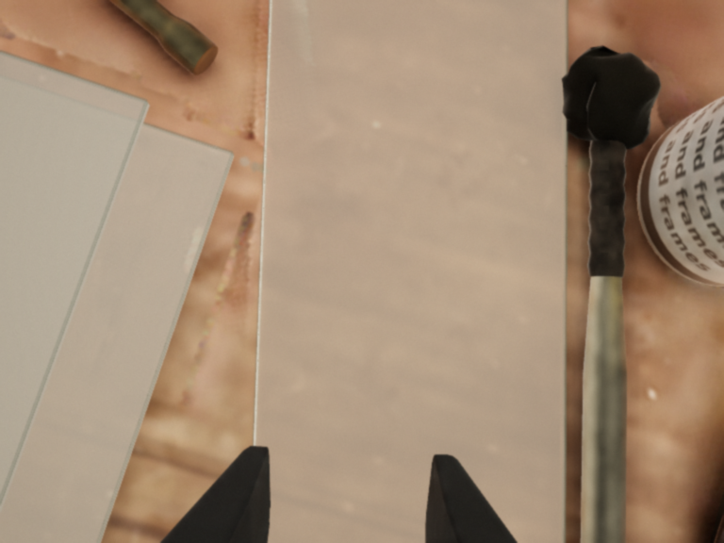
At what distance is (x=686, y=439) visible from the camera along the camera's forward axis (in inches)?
7.90

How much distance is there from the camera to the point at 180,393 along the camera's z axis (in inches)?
7.63

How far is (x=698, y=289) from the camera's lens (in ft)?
0.669

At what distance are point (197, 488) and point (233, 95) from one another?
0.104m

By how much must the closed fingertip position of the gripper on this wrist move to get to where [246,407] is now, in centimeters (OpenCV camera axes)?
(-2.8, 0.5, 8.6)

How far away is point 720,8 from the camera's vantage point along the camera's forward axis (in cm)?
21.1

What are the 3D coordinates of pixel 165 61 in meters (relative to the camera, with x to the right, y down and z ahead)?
(-0.053, -0.056, 0.200)

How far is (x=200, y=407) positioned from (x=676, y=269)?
0.131 m

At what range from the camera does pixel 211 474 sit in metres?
0.193

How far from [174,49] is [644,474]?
0.545ft

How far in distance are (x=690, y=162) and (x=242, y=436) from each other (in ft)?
0.422

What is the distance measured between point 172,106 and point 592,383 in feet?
0.429

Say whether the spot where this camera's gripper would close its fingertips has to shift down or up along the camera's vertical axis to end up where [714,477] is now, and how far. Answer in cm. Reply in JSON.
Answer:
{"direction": "down", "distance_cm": 2.4}

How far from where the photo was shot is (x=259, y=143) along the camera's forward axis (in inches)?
7.87

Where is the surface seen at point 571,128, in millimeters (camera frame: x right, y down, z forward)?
(55, -37, 196)

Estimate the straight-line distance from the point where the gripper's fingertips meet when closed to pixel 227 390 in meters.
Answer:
0.092

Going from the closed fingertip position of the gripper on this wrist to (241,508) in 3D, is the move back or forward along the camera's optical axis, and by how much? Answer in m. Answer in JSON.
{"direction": "back", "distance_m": 0.024}

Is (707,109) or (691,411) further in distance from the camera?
(691,411)

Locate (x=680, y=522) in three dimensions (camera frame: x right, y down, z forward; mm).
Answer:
(85, 67, 199)

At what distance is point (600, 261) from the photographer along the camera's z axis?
19.0 cm

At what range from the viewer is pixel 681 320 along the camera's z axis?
20.3 cm

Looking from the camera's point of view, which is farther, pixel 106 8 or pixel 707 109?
pixel 106 8

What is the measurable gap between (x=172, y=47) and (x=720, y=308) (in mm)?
162

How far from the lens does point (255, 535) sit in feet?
0.310
